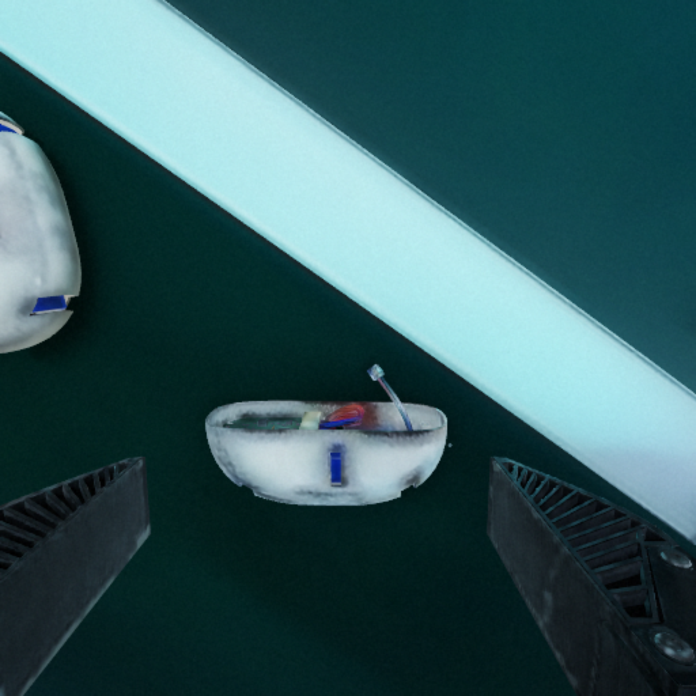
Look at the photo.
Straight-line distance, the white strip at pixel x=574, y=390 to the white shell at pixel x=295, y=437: 12.4 cm.
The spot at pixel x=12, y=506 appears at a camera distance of 9.6 cm.
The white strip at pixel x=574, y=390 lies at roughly 17.6 cm from the camera.
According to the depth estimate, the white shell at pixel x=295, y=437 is 14.9 cm from the camera.
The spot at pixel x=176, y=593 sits 19.4 cm from the camera.
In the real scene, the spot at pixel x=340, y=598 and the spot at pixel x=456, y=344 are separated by 13.5 cm, point to point.
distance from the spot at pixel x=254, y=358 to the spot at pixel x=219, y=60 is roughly 12.1 cm
